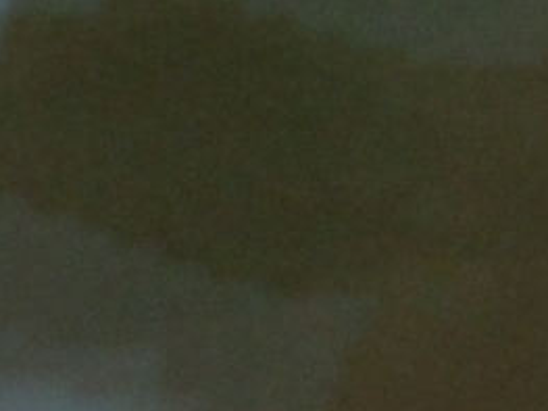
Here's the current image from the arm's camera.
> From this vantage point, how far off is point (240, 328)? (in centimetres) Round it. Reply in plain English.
In camera coordinates, point (240, 328) has a depth of 8 cm.
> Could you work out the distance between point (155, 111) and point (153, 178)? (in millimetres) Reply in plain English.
The real-world distance between point (155, 111) and point (153, 178) is approximately 3 mm.
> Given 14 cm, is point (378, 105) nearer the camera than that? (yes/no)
yes
